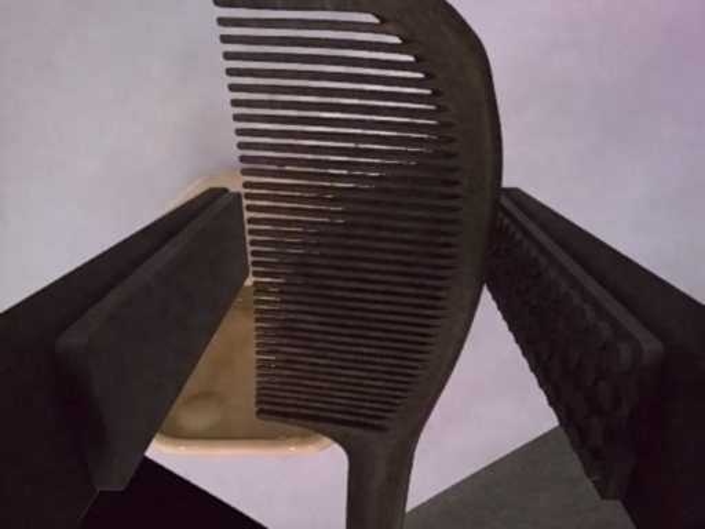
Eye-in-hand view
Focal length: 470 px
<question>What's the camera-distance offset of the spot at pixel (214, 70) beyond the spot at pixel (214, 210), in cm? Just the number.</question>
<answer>13.0</answer>
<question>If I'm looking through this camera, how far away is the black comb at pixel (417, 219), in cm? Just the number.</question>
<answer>9.5</answer>
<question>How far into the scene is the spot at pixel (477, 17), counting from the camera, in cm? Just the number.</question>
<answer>20.4</answer>
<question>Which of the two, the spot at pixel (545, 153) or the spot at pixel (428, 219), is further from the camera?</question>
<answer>spot at pixel (545, 153)</answer>
